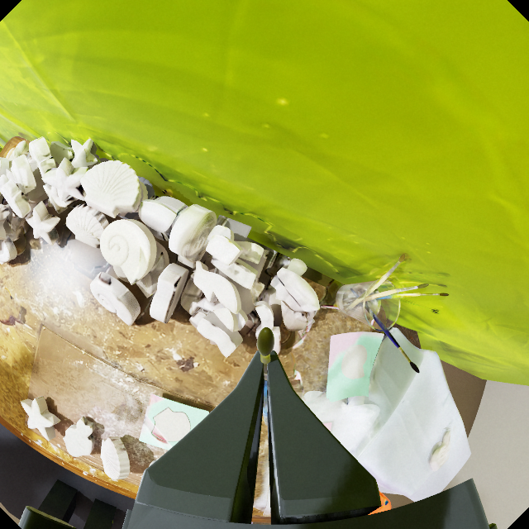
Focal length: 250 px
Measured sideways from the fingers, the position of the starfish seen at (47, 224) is 28.8 cm left.
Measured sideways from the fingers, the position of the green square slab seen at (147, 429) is 16.1 cm left.
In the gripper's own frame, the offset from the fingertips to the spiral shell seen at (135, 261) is 15.3 cm left, 2.1 cm down and 15.1 cm forward.
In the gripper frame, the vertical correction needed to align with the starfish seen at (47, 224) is 3.4 cm up.
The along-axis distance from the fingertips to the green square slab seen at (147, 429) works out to 5.6 cm.
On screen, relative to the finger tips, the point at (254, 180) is higher.
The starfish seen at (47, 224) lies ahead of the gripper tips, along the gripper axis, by 14.6 cm.
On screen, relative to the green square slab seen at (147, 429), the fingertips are higher.
